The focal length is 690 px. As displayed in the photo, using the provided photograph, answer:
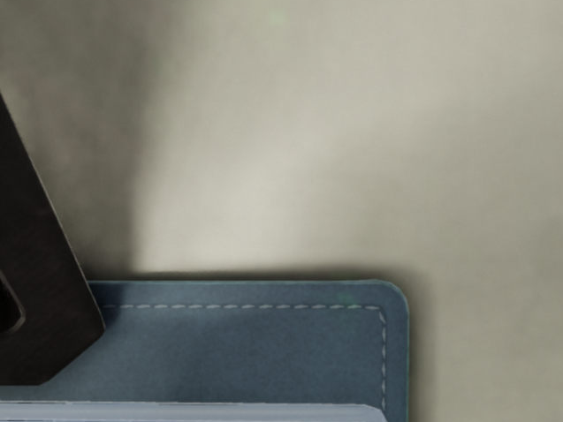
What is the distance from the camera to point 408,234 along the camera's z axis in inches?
4.53

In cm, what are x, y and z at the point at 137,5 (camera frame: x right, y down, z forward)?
(-2.3, -3.3, 11.1)

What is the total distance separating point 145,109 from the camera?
0.375 feet

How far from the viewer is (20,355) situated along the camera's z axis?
106mm

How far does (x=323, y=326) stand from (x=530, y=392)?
0.125ft

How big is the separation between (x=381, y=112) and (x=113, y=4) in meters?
0.05

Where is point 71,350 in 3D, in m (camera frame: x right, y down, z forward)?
(-0.034, 0.022, 0.112)

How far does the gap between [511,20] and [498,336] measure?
0.171ft

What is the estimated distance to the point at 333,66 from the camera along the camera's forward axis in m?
0.11

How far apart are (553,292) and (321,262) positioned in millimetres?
39

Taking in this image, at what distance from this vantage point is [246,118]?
0.11 m

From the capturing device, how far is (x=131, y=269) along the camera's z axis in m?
0.12

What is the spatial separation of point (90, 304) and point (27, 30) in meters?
0.05

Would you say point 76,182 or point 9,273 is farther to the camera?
point 76,182

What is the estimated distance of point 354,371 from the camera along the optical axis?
4.59 inches

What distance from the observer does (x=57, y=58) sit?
114mm

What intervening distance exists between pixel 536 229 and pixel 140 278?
2.64 inches

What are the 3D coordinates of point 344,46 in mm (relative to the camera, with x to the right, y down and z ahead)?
(10, -26, 110)

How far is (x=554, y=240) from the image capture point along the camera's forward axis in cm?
11.3

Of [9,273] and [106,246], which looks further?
[106,246]
